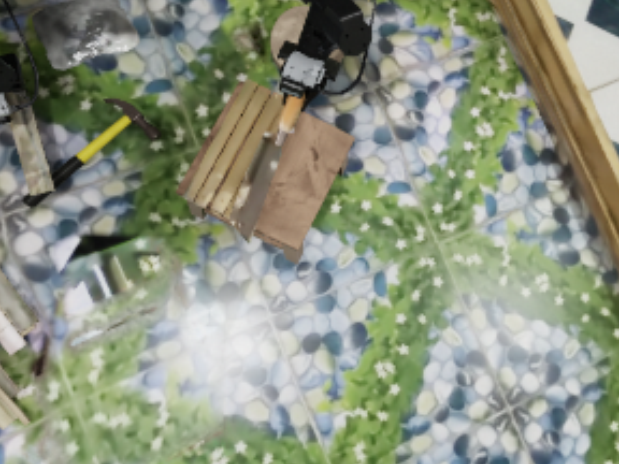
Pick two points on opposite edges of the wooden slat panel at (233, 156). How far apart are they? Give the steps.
True span: about 24.8 cm
Endpoints: (205, 208), (270, 90)
Span in the image = sqrt((270 - 205)^2 + (208 - 90)^2) = 135 px
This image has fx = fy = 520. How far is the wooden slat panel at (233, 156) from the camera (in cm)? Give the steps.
Depth = focal length * true span / span in the image = 520 * 24.8 / 135 = 95.5 cm
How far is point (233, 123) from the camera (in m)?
0.956
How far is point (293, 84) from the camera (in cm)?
81.5
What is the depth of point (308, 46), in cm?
84.8
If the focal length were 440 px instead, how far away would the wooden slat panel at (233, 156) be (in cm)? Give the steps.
Depth = focal length * true span / span in the image = 440 * 24.8 / 135 = 80.8 cm
